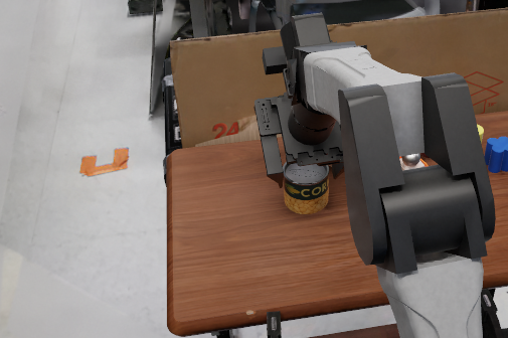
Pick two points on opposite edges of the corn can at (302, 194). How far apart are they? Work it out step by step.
True size ≈ 6.0 cm
Endpoints: (284, 196), (327, 193)
Size in pixels = √((327 − 284)² + (196 − 193)²) = 43 px
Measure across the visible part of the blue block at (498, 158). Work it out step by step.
True size ≈ 5.6 cm
Endpoints: (495, 172), (503, 136)
Size in pixels = √((503 − 495)² + (172 − 136)²) = 37 px
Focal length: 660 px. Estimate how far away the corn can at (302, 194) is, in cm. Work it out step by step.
Distance = focal length × true size / size in pixels = 660 × 6.0 / 43 = 92.1 cm
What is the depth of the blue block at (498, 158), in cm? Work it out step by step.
Distance = focal length × true size / size in pixels = 660 × 5.6 / 37 = 99.9 cm
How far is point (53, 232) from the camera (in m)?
1.949
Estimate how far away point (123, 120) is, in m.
2.413
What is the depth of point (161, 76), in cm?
265.5
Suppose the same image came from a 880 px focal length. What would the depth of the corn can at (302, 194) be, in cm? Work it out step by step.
Distance = focal length × true size / size in pixels = 880 × 6.0 / 43 = 122.8 cm
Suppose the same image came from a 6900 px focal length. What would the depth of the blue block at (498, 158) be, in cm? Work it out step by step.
Distance = focal length × true size / size in pixels = 6900 × 5.6 / 37 = 1044.3 cm
